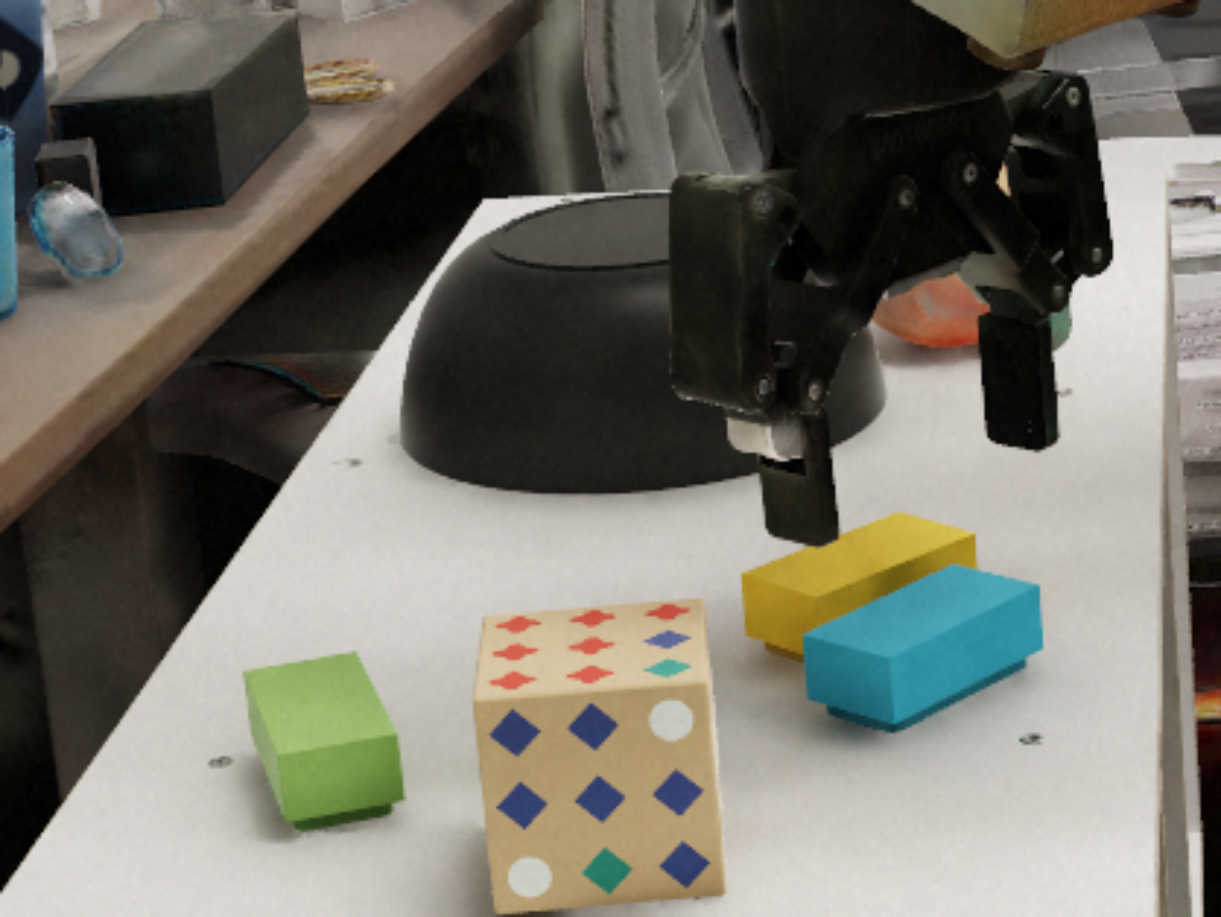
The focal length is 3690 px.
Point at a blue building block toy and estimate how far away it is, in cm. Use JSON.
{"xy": [886, 684], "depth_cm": 99.2}
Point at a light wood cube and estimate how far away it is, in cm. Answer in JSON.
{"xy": [644, 757], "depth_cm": 90.1}
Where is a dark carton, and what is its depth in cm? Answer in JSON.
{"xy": [246, 94], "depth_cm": 201.7}
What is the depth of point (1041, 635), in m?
1.036
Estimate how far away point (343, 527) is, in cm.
120.4
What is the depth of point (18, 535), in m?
2.762
